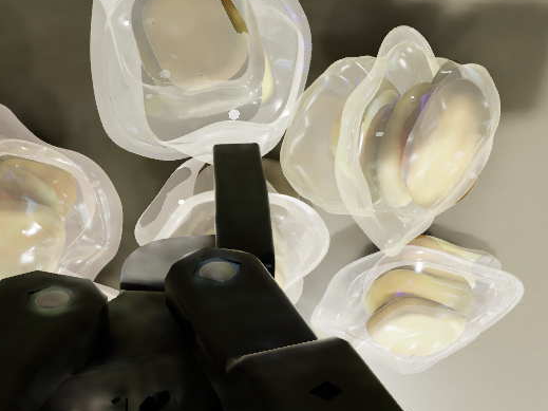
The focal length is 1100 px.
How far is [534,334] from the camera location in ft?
1.08

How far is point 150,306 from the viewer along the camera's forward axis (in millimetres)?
128

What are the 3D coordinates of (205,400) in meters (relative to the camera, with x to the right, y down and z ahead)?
(-0.008, 0.022, 0.125)

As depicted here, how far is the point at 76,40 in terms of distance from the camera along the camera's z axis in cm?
24.7

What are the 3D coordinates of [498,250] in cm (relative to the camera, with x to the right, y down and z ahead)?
(6.1, 1.2, 30.4)

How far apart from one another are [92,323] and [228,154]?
5.1cm

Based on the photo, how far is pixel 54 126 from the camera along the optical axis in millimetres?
263

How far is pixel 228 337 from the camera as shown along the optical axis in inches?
4.46

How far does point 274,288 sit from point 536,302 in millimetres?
212

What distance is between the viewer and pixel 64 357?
113mm

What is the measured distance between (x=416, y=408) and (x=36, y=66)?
0.17 metres

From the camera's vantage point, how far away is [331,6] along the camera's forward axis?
0.812ft

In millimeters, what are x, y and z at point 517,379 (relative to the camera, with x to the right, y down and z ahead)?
(75, 54, 342)

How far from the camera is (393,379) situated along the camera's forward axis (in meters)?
0.34

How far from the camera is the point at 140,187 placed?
27.8cm

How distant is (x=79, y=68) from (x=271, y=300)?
14.6cm
